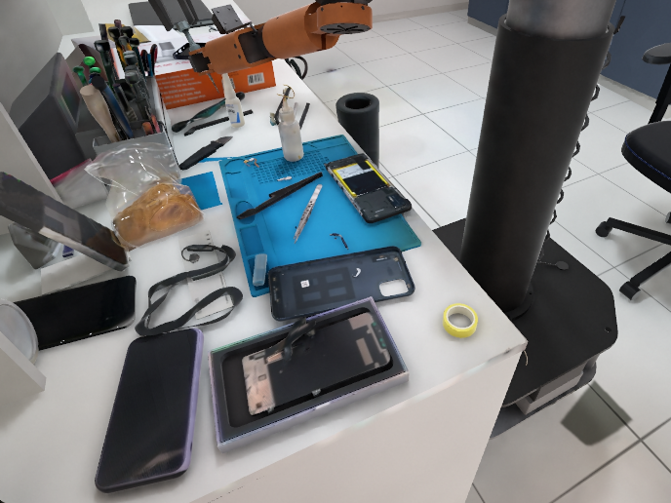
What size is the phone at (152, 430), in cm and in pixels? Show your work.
Actual span ≈ 14.5 cm
Endpoints: (138, 487), (177, 330)
Span in pixels = √((177 - 138)² + (487 - 330)²) = 162 px
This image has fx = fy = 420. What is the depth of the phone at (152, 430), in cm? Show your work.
Depth = focal length × actual span / span in pixels = 420 × 14.5 / 162 = 37.6 cm
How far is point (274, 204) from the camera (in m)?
0.633
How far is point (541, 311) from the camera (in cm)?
93.4
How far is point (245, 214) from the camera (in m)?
0.605
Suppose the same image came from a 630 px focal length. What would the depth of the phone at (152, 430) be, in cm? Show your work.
Depth = focal length × actual span / span in pixels = 630 × 14.5 / 162 = 56.4 cm
